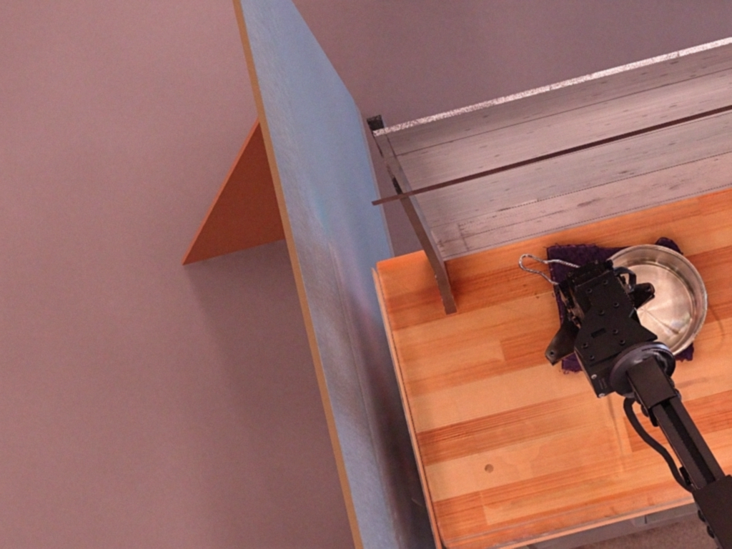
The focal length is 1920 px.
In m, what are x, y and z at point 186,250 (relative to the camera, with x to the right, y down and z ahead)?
(-0.204, -0.027, 2.186)

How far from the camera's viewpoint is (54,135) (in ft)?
7.481

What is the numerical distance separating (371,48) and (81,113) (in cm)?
35.4

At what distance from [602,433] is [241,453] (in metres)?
0.665

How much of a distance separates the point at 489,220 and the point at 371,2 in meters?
0.765

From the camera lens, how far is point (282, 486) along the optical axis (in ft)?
7.057

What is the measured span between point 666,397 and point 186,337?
989 millimetres

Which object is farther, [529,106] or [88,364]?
[88,364]

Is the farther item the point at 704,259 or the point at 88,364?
the point at 88,364

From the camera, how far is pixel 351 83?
7.347ft

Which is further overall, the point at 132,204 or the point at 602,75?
the point at 132,204

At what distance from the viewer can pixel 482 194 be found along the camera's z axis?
146.8 centimetres

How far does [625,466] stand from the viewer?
158.8 cm

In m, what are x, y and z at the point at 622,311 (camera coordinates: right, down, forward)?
(0.182, 0.026, 1.358)

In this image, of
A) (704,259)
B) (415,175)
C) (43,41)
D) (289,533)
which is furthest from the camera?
(43,41)

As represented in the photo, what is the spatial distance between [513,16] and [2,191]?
0.637 meters

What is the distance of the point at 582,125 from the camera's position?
1353 millimetres

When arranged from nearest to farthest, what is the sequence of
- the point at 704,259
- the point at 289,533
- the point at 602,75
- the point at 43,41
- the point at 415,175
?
the point at 602,75, the point at 415,175, the point at 704,259, the point at 289,533, the point at 43,41

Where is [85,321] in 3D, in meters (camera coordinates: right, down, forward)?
(-0.326, 0.054, 2.226)

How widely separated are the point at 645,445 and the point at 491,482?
5.19 inches

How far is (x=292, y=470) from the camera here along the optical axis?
2.153 meters

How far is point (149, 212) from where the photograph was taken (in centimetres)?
224.2

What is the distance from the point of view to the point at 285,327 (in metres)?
2.189
